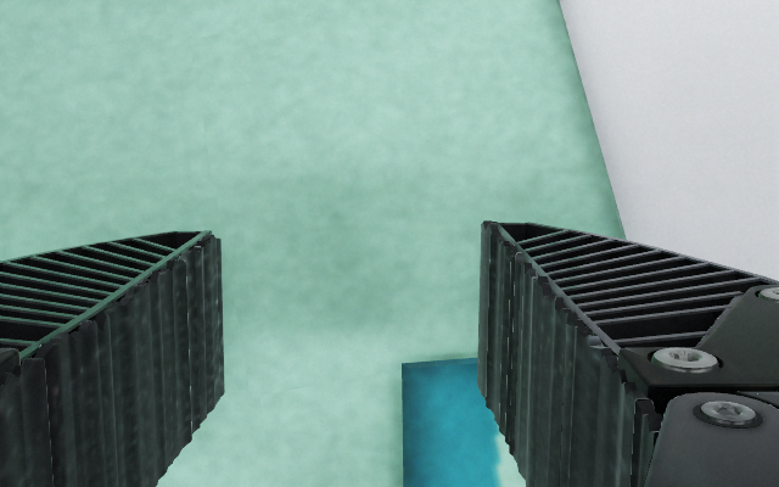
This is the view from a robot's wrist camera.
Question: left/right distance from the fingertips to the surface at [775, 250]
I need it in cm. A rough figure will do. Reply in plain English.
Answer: The side-to-side move that centers the gripper on the surface at [775, 250] is 8 centimetres to the right.

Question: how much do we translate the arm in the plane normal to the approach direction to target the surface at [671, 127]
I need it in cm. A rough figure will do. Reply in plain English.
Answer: The horizontal and vertical correction to target the surface at [671, 127] is 6 centimetres to the right and 2 centimetres up.

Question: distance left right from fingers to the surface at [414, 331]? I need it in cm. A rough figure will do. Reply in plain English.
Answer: Relative to the jaws, the side-to-side position of the surface at [414, 331] is 1 centimetre to the right.

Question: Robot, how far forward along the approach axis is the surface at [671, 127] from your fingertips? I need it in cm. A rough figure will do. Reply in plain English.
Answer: Along the gripper's pointing direction, the surface at [671, 127] lies ahead of the fingertips by 5 centimetres.

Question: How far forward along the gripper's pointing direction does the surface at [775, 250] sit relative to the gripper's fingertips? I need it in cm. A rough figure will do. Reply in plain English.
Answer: The remaining forward travel before the fingers are even with the surface at [775, 250] is 4 centimetres.

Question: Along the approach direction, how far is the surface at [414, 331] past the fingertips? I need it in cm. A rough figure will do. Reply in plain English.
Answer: Only counting the approach direction, the surface at [414, 331] is forward of the fingertip plane by 3 centimetres.

